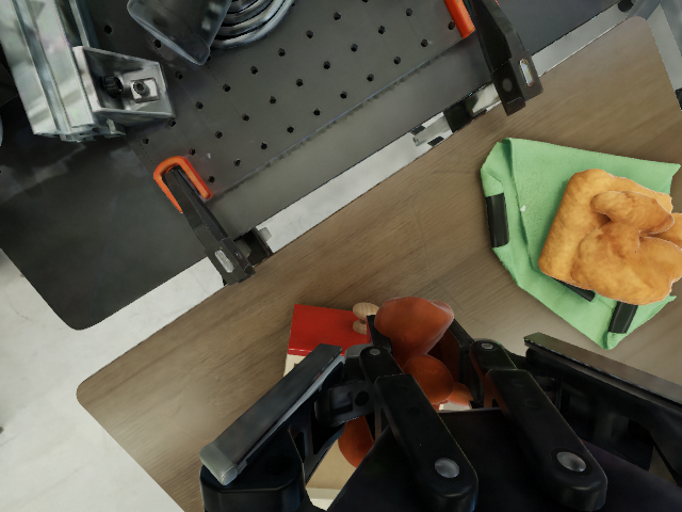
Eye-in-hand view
Prompt: Approach-axis distance from fingertips to the orange plush toy near (x=614, y=241), please. Tell me briefly.
Response: I'd say 95 mm.

Prompt: up/down in my cam frame to face the orange plush toy near (x=614, y=241)
Tell me briefly.
Response: I'd say up.

Prompt: Estimate the left/right move needed to align the gripper with the orange plush toy near (x=614, y=241). Tell me briefly.
Response: 184 mm to the right, roughly.

